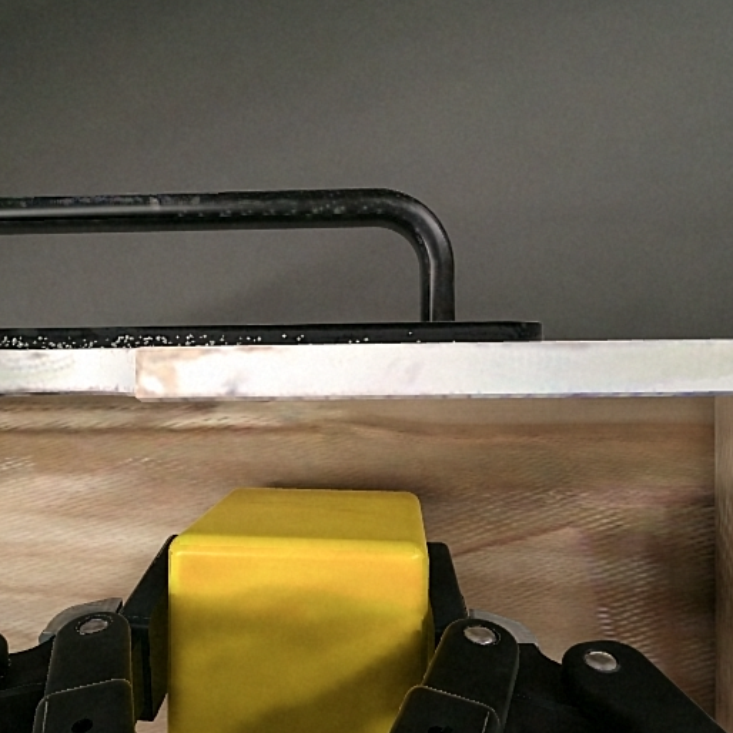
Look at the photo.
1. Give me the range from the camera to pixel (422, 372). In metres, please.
It's 0.110 m away.
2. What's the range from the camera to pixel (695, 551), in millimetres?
Looks like 179 mm.
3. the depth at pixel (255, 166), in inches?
I'd estimate 11.9 in.
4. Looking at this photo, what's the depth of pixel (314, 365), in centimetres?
That's 11.0 cm.
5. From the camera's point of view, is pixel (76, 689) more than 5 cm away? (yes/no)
yes
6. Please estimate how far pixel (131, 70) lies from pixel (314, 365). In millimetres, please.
My estimate is 257 mm.
